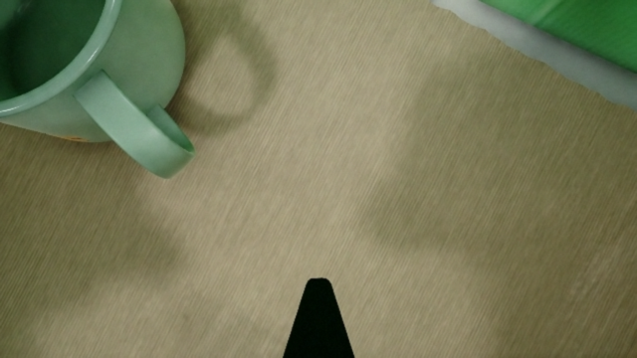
[INFO] sensor-to-surface at (522, 292) distance: 0.225 meters
[INFO] sensor-to-surface at (470, 126) distance: 0.229 meters
[INFO] sensor-to-surface at (563, 200) distance: 0.227 meters
